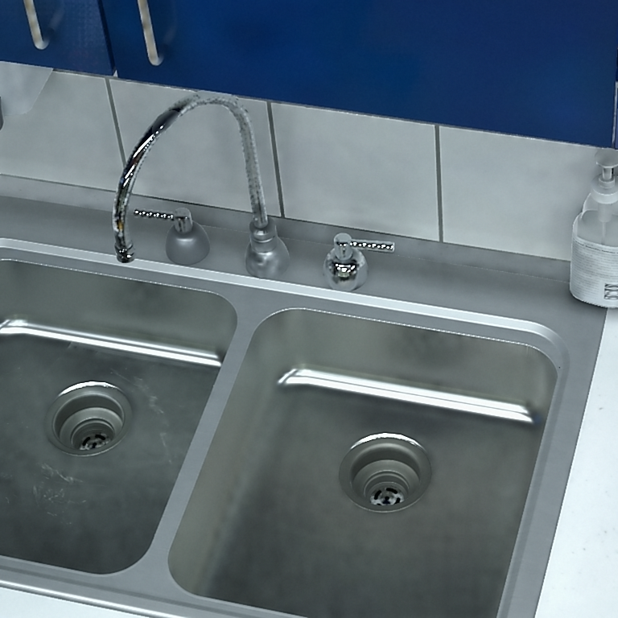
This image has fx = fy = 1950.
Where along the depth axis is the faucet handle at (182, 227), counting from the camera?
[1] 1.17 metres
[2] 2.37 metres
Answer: 2
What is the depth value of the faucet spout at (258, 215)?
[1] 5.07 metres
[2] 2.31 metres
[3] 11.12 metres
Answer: 2
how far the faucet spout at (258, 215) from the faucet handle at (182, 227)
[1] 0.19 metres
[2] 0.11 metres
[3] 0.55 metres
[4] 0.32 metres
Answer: 2
